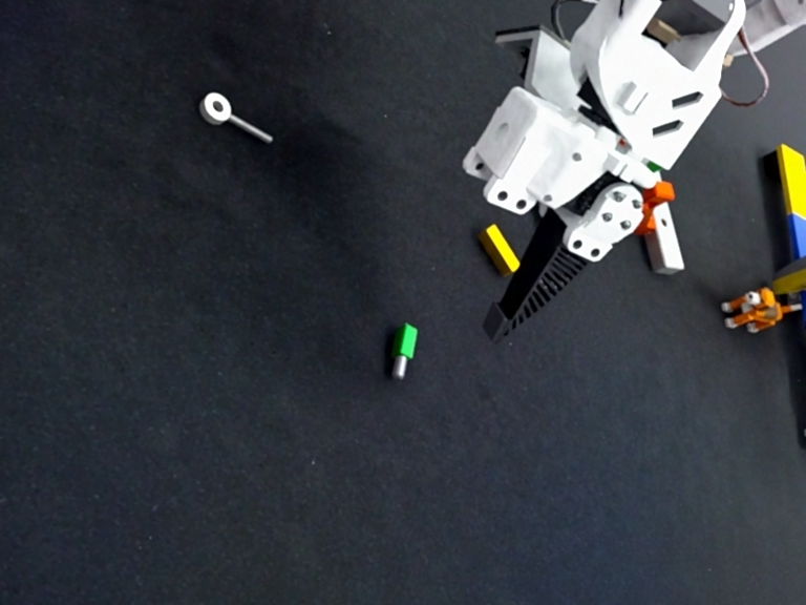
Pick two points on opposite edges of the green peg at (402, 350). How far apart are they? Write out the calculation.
Physical size ≈ 2.8 cm
Endpoints: (396, 380), (408, 324)
Size in the image = √((408 − 396)² + (380 − 324)²) = 57 px
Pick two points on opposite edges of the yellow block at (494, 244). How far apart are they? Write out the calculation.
Physical size ≈ 2.7 cm
Endpoints: (484, 229), (512, 271)
Size in the image = √((512 − 484)² + (271 − 229)²) = 50 px
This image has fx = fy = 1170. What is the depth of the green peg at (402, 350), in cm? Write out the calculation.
Distance from the camera = focal length × physical size ÷ size in the image = 1170 × 2.8 ÷ 57 = 57.5 cm
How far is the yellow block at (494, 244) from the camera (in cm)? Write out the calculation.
Distance from the camera = focal length × physical size ÷ size in the image = 1170 × 2.7 ÷ 50 = 63.2 cm
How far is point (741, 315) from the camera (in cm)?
73.6
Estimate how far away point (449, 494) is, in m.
0.542
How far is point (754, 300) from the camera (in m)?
0.715
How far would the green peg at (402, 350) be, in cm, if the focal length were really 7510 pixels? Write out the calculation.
Distance from the camera = focal length × physical size ÷ size in the image = 7510 × 2.8 ÷ 57 = 368.9 cm
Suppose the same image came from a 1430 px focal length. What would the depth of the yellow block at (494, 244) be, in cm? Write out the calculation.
Distance from the camera = focal length × physical size ÷ size in the image = 1430 × 2.7 ÷ 50 = 77.2 cm
